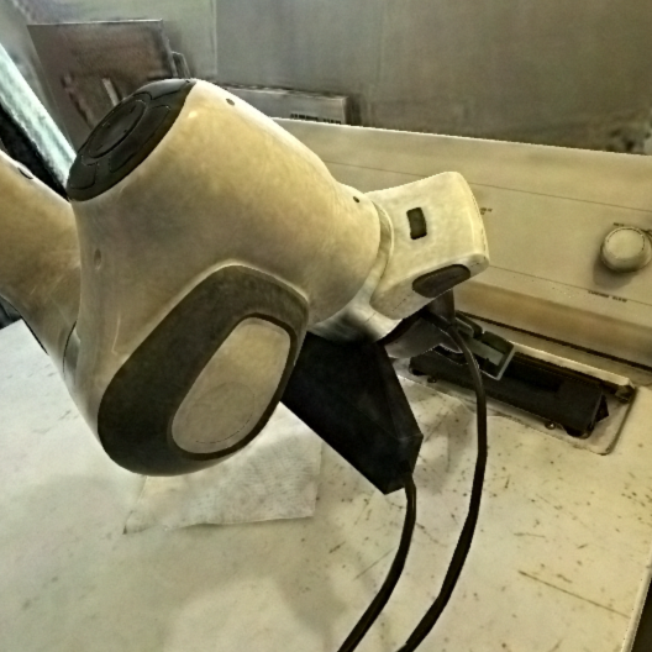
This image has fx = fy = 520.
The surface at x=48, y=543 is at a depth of 0.43 m.
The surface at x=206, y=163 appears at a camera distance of 0.20 m.
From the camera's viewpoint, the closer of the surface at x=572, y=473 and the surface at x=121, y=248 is the surface at x=121, y=248.
